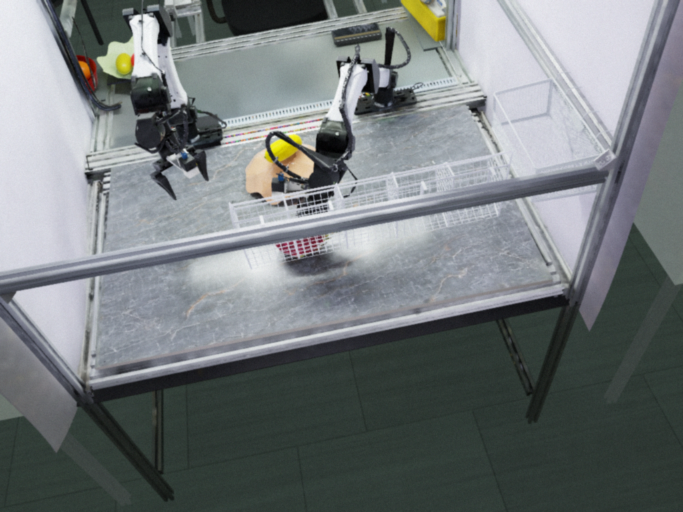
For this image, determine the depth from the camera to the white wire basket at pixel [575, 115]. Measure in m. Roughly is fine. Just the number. 1.3
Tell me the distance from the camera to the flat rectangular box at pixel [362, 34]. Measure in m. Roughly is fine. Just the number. 2.2
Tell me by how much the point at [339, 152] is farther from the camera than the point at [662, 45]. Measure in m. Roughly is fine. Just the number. 0.4
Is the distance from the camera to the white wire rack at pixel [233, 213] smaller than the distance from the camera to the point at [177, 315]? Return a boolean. true
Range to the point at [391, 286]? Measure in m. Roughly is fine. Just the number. 1.5
